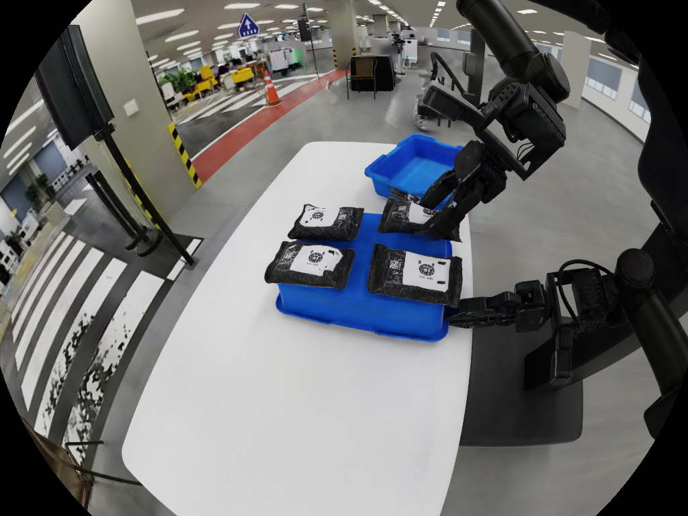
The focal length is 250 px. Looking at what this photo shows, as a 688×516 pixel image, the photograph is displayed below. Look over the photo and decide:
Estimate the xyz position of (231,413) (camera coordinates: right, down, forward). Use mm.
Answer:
(-192, 265, 336)

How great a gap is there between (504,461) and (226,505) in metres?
1.125

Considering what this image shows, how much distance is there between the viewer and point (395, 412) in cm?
32.3

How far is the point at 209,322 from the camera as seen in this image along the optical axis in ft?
1.492

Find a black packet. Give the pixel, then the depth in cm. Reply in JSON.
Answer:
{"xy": [396, 216], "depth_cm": 39.1}

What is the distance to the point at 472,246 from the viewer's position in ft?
4.793

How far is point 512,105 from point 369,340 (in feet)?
1.320

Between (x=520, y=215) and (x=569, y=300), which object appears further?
(x=520, y=215)

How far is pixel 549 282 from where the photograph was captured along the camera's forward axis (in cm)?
29.9

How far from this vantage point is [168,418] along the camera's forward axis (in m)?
0.321

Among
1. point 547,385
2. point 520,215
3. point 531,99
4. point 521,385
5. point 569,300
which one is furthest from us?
point 520,215

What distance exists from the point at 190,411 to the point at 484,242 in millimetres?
1702

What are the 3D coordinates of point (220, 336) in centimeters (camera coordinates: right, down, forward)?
(-24.3, 15.6, 43.3)

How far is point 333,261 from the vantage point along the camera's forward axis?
0.372m

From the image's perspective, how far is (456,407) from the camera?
12.27 inches

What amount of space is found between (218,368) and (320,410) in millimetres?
206

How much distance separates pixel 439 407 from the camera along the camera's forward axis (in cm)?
31.7

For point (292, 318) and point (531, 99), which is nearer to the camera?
point (531, 99)
